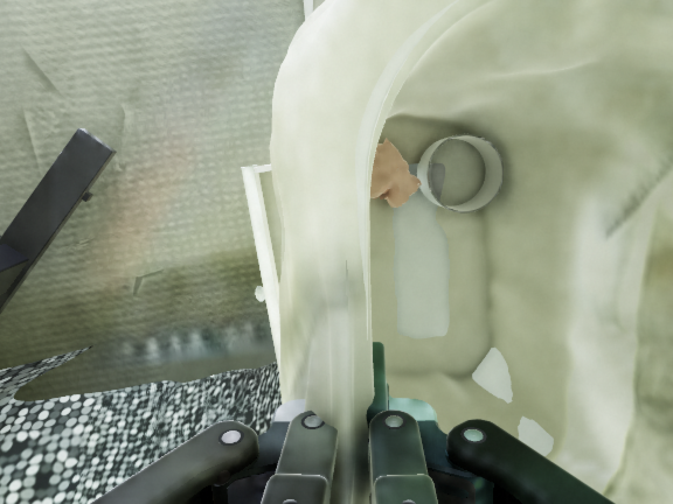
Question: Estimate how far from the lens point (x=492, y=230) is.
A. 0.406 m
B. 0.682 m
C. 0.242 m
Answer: A.

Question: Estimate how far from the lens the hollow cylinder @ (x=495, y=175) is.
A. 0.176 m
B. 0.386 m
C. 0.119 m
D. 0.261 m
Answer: B.

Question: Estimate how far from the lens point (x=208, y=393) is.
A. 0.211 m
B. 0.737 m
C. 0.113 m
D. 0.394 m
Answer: B.

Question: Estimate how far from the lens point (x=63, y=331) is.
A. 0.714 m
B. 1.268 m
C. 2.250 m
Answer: B.

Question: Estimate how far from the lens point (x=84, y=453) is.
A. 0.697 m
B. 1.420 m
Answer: A.

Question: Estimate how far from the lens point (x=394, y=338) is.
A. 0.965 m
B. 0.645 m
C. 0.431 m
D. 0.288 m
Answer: C.

